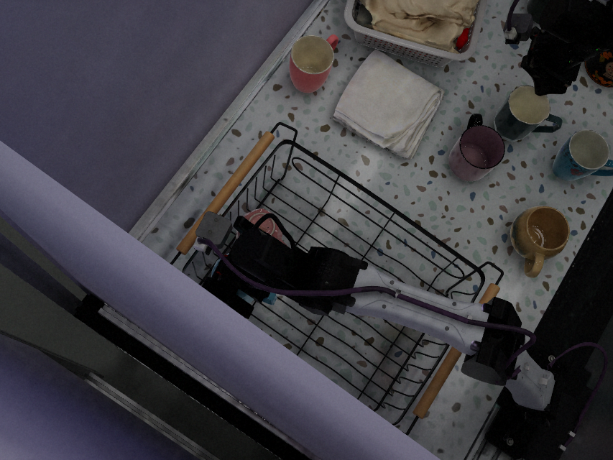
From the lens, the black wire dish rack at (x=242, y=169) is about 1.15 metres away.
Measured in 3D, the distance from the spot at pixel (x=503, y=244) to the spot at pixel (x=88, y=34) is 0.90 metres.
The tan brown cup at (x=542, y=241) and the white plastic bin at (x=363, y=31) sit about 0.54 metres from each other.
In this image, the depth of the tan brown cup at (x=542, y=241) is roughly 1.37 metres.
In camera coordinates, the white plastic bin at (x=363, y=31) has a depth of 1.35 metres.
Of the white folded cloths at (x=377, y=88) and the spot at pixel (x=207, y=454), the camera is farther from the spot at pixel (x=207, y=454).
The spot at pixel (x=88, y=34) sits 0.77 metres from the camera.
